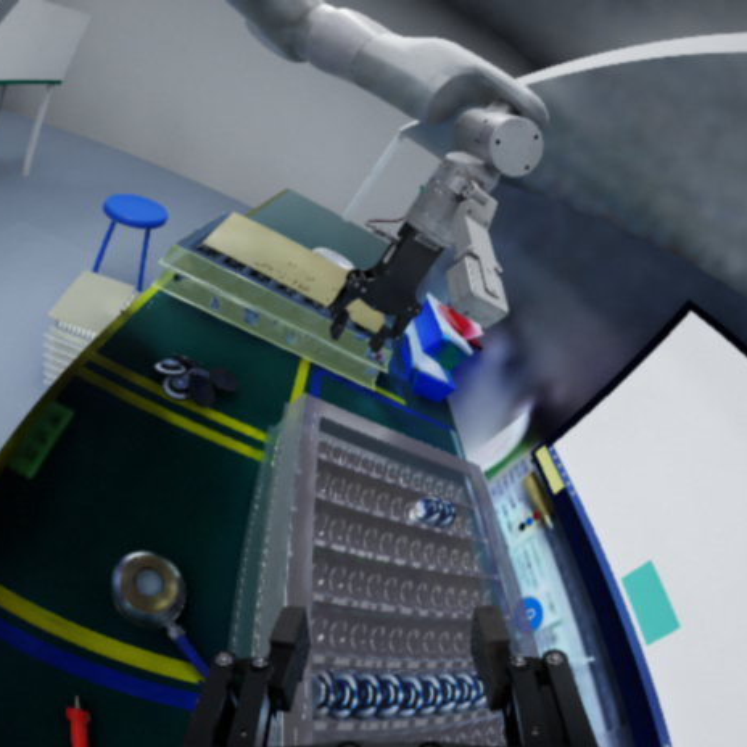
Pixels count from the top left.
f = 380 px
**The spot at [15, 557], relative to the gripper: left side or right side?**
Hmm, left.

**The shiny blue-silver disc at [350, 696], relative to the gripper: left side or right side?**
Hmm, left.

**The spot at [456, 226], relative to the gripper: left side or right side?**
Hmm, right.

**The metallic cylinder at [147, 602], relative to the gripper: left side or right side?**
Hmm, left.

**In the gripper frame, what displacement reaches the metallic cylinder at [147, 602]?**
It's 16.7 cm left, 7.7 cm down and 8.6 cm forward in the gripper's frame.

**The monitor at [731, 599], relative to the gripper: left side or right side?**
Hmm, right.

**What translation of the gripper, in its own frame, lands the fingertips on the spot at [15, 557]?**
In the end effector's own frame, reaching the spot at [15, 557] takes a move of 27.9 cm left, 5.3 cm down and 5.5 cm forward.

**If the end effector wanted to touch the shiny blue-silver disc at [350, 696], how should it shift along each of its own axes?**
The fingertips will meet the shiny blue-silver disc at [350, 696] after a gripper-frame move of 2.6 cm left, 13.0 cm down and 7.6 cm forward.

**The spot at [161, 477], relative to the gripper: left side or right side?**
Hmm, left.

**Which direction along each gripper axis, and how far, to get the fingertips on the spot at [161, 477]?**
The hand-frame displacement from the fingertips to the spot at [161, 477] is 21.4 cm left, 2.2 cm down and 20.1 cm forward.

